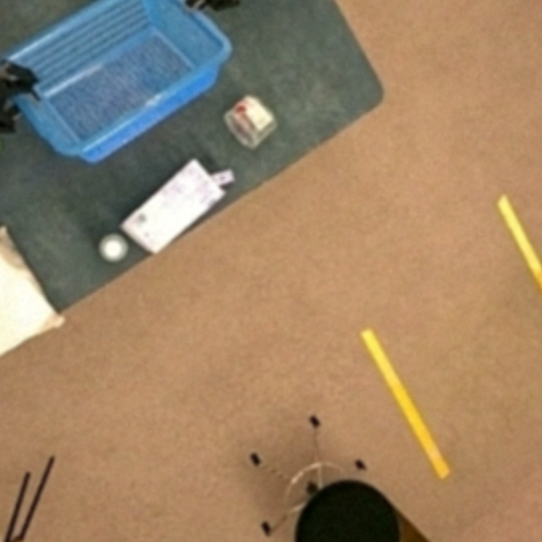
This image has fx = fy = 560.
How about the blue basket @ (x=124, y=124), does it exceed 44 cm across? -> no
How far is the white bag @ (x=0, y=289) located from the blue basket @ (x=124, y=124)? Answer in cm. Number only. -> 48.4
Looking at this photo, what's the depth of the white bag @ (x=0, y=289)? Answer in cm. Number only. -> 113.0
